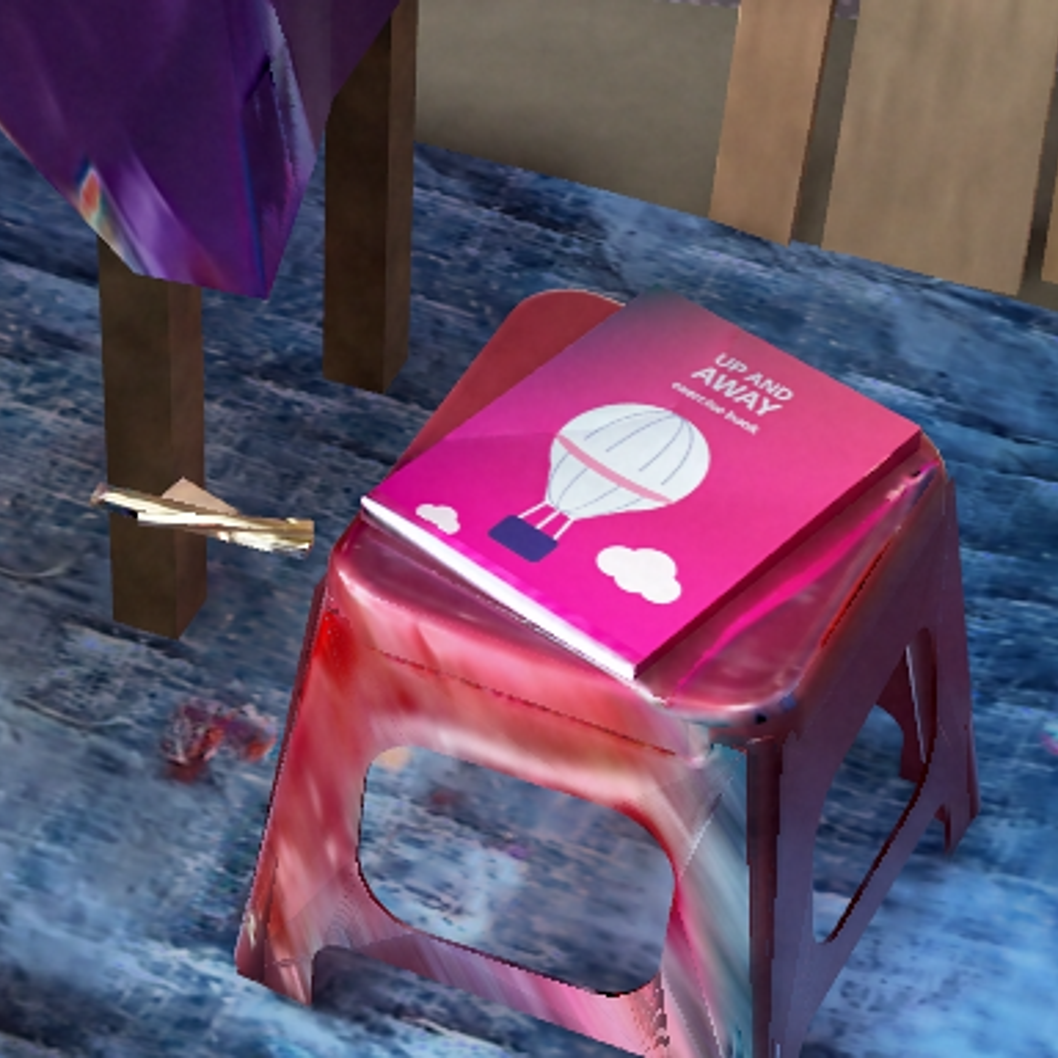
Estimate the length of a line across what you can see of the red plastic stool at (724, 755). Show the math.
Actual size ~ 37.3 cm
Opposite edges: (270, 793), (975, 735)
Apparent size = sqrt((975 - 270)**2 + (793 - 735)**2) = 707 px
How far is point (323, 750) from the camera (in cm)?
176.3
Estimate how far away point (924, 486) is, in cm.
175.6
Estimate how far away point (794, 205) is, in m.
2.346
